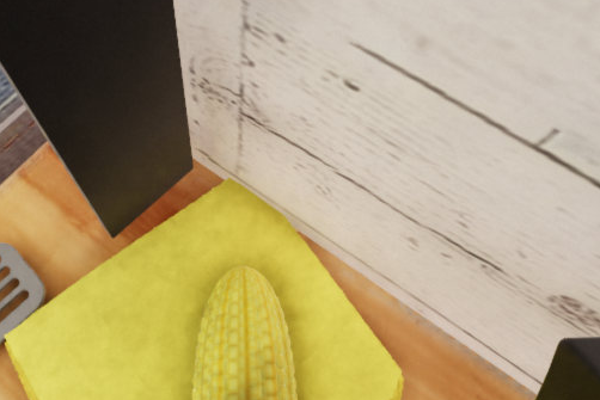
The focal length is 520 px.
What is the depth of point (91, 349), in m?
0.18
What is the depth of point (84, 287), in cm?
19.2
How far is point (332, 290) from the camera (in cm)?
19.5
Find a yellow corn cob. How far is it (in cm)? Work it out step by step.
Location: (234, 370)
Opposite edges: (196, 355), (292, 355)
Span in the image = 292 - 196 = 96 px
Physical span ~ 3.1 cm
Depth = focal length * physical span / span in the image = 520 * 3.1 / 96 = 16.8 cm
